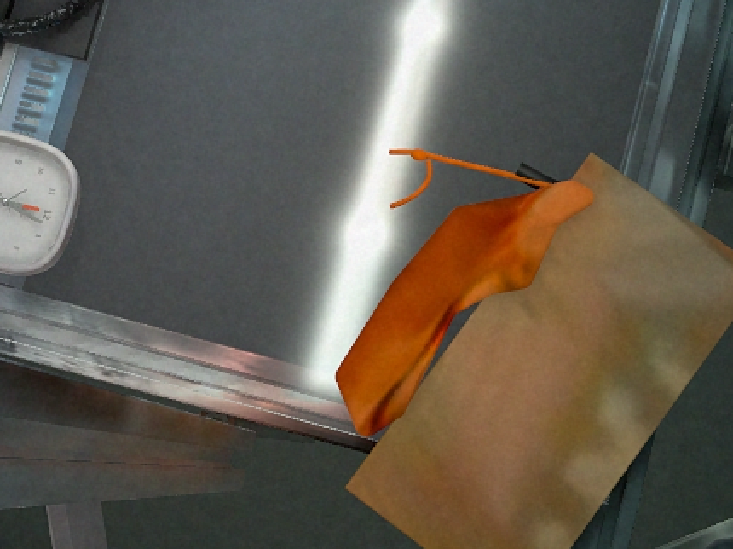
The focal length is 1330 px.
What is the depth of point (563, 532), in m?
0.828
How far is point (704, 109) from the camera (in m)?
0.899
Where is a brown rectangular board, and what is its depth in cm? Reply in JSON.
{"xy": [530, 416], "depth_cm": 84.1}
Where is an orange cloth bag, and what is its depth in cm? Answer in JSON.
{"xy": [513, 254], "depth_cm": 85.1}
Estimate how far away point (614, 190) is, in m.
0.860
